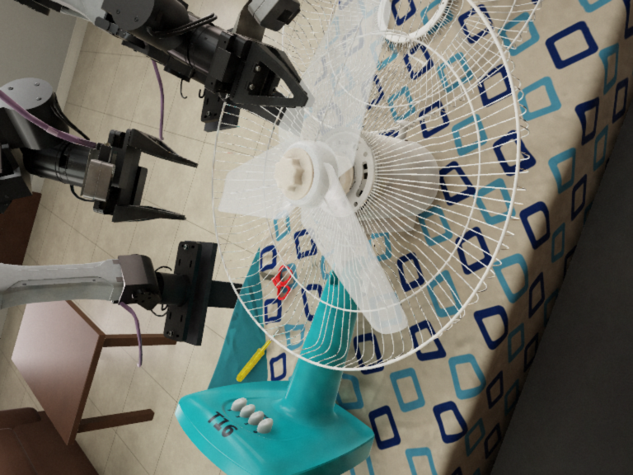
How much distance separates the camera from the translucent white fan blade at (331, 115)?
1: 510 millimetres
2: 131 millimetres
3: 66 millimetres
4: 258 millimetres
1
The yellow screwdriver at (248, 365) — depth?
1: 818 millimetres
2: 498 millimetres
1
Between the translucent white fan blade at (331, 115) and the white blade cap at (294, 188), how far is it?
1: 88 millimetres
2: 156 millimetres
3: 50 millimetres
1
